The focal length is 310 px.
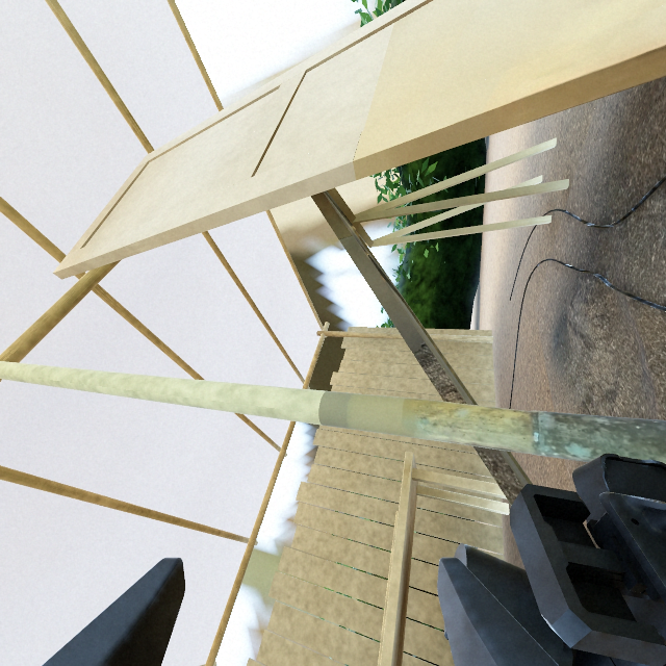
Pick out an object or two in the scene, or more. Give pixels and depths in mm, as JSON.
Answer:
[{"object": "round wooden pole", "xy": [609, 434], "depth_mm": 471}, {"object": "pale wooden panel", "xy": [384, 71], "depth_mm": 783}]

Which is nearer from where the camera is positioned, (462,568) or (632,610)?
(462,568)

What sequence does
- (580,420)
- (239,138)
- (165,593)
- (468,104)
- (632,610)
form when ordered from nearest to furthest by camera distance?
(165,593), (632,610), (580,420), (468,104), (239,138)

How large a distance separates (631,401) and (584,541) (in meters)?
0.937

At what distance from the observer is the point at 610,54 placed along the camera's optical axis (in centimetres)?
43.3

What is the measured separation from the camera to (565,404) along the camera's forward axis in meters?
1.253

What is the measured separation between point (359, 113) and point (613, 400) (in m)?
1.056

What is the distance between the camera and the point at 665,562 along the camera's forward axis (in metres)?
0.131

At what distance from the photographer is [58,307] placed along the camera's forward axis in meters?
1.493

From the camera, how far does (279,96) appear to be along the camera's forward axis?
1.062 m

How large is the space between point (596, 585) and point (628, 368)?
37.07 inches

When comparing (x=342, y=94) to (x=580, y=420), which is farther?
(x=342, y=94)

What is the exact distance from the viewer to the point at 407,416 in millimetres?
581

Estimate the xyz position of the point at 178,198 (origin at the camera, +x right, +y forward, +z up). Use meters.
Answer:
(-0.517, 1.035, 0.451)

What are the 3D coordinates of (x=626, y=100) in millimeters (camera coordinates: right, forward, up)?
(745, 783, 590)

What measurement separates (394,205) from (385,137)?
3.186 feet

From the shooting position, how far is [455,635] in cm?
6.3

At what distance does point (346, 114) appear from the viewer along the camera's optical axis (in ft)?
2.482
